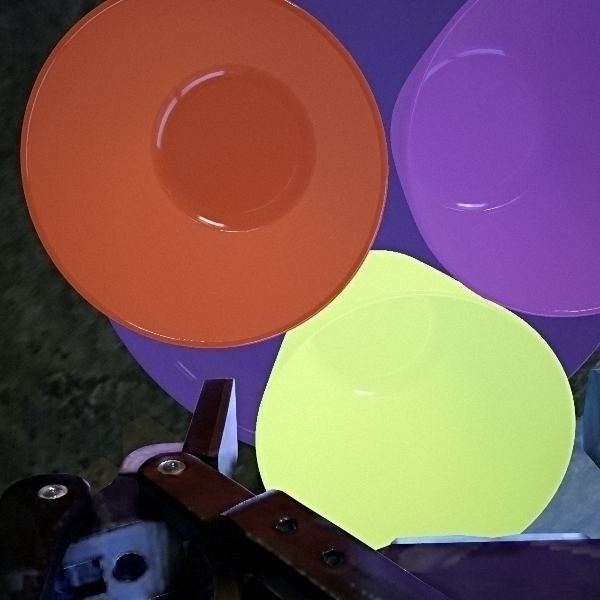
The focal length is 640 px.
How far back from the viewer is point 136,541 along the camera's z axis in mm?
105

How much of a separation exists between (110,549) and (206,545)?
0.79 inches

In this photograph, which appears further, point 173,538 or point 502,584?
point 173,538

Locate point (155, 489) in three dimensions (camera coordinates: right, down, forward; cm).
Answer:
(-2.3, 3.1, 10.4)

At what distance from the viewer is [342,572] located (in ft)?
0.26

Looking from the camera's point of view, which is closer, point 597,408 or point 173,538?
point 173,538

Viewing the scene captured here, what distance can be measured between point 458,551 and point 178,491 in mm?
44

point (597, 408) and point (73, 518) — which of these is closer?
point (73, 518)

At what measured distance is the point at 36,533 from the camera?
0.09 m

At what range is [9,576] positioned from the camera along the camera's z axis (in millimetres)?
84

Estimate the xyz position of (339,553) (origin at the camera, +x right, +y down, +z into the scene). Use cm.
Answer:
(0.5, 3.2, 8.3)

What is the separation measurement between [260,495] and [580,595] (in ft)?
0.15

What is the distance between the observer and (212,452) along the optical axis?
0.12 m

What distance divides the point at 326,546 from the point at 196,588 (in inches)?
1.65

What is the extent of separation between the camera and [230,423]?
14.1 centimetres

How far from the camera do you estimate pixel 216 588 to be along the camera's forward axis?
0.09 metres

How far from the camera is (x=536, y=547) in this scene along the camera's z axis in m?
0.09

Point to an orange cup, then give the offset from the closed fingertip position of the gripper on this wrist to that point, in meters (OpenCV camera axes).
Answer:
(229,169), offset (-0.050, -0.067, 0.044)
